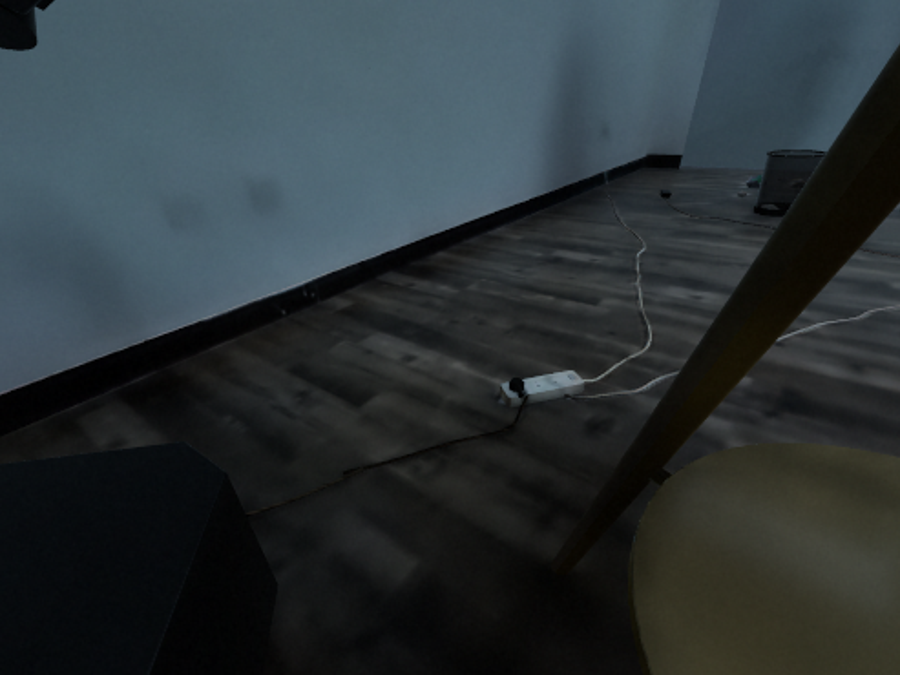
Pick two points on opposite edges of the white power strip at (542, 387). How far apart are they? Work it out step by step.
True size ≈ 18.6 cm
Edges: (500, 396), (582, 380)
Apparent size = √((582 - 500)² + (396 - 380)²) = 84 px
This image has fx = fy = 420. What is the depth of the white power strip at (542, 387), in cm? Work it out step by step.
Depth = focal length × true size / apparent size = 420 × 18.6 / 84 = 93.0 cm
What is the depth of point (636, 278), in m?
1.498
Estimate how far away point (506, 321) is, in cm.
125.2
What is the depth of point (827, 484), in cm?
34.5
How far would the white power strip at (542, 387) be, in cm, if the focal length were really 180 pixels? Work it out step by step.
Depth = focal length × true size / apparent size = 180 × 18.6 / 84 = 39.9 cm
